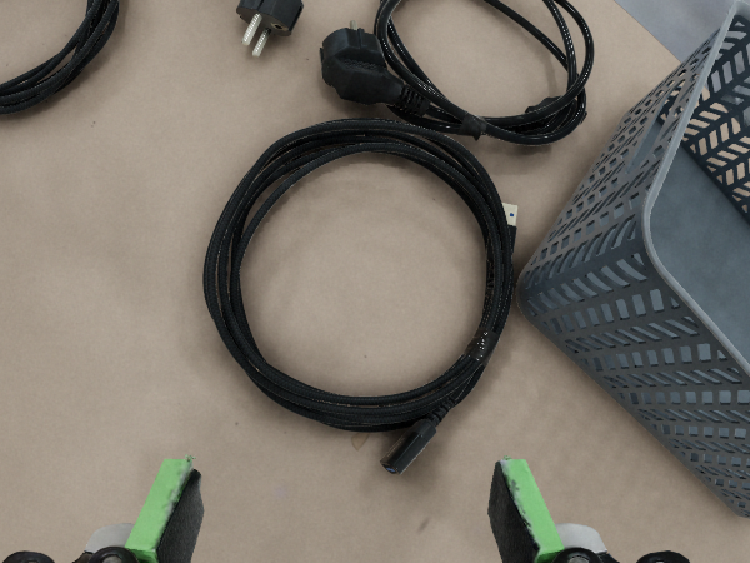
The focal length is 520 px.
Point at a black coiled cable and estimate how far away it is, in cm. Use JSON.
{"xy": [234, 339], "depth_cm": 23.8}
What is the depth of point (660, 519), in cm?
28.3
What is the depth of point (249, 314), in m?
0.260
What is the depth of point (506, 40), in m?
0.354
